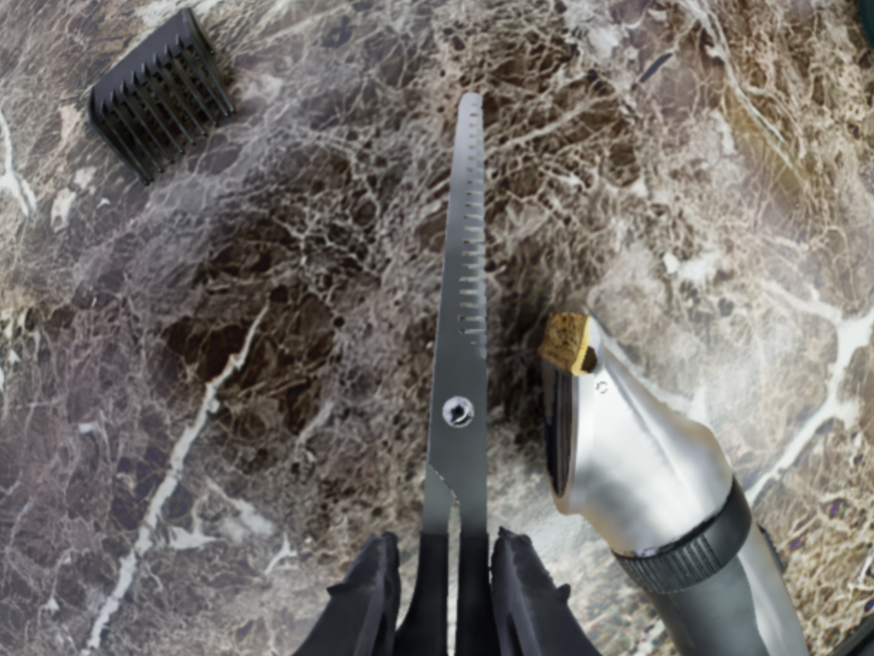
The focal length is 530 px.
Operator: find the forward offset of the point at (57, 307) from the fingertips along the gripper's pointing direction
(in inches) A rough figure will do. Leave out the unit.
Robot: 3
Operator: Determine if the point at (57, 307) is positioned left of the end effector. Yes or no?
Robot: Yes
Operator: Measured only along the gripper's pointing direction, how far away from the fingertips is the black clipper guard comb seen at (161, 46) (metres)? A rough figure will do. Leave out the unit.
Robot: 0.11
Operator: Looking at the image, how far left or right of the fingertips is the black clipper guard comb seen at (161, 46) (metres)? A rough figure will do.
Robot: left 0.10
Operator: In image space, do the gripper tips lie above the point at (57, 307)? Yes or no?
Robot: No
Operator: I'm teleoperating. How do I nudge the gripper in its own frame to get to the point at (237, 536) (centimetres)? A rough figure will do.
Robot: left 7, down 5, forward 4
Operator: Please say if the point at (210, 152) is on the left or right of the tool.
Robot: left
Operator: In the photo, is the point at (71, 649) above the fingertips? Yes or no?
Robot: No
